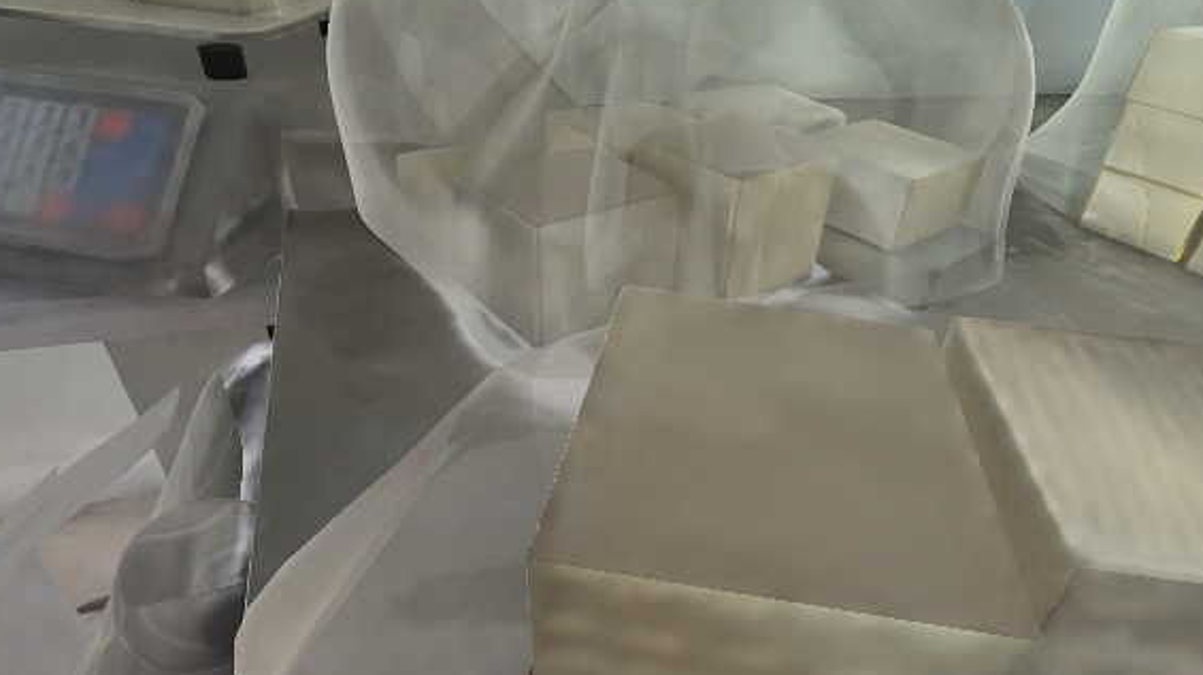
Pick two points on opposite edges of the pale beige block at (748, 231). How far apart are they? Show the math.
Actual span ≈ 5.3 cm
Endpoints: (746, 276), (751, 170)
Span in pixels = √((751 − 746)² + (276 − 170)²) = 106 px
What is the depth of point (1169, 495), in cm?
11.3
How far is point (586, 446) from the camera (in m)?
0.116
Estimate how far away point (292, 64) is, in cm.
46.3
